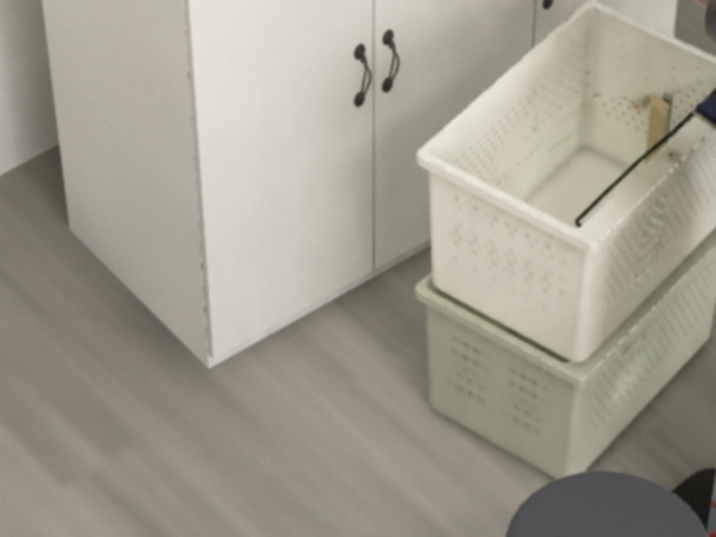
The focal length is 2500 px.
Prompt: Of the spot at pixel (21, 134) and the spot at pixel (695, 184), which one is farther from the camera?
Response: the spot at pixel (21, 134)

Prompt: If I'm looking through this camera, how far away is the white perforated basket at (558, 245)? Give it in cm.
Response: about 415 cm

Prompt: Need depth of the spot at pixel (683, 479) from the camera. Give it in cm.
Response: about 456 cm

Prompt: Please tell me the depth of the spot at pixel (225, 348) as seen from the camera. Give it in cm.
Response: about 473 cm

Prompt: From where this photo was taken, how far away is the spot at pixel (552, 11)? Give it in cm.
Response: about 477 cm

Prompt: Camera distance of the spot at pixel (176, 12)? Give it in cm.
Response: about 417 cm

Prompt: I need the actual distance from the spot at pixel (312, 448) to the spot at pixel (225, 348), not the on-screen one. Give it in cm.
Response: about 27 cm

